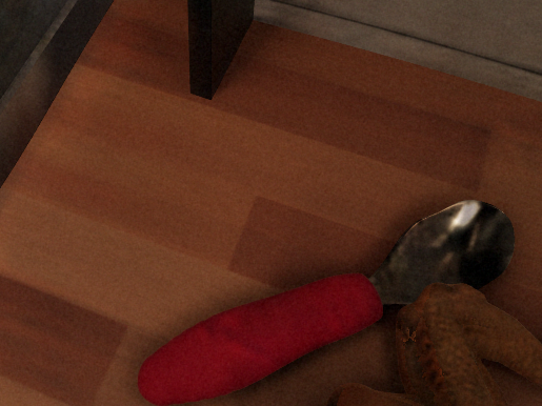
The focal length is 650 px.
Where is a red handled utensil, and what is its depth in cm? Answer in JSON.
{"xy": [218, 369], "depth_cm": 19.1}
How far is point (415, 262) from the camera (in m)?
0.217
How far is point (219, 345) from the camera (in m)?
0.193
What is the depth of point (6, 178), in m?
0.238
